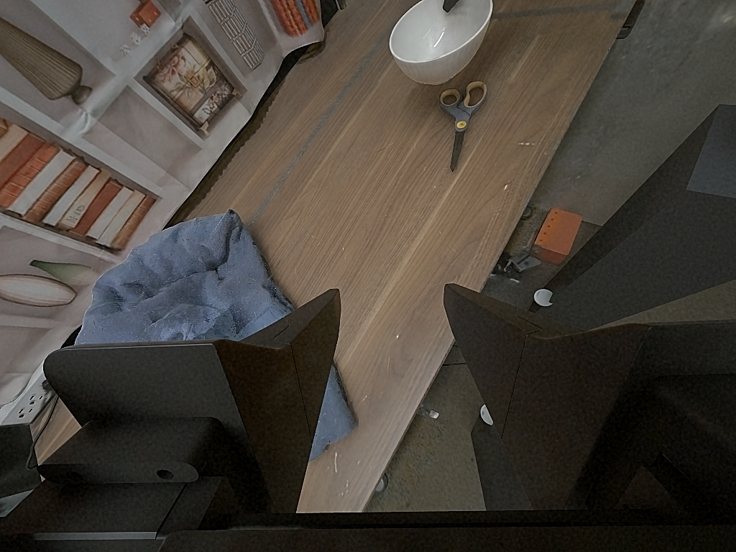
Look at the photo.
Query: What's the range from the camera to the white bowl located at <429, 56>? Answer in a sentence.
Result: It's about 40.5 cm away.
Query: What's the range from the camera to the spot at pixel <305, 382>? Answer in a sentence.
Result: It's about 6.8 cm away.
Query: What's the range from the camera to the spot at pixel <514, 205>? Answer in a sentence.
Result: It's about 35.6 cm away.
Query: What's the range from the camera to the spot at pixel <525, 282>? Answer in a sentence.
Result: It's about 110.7 cm away.
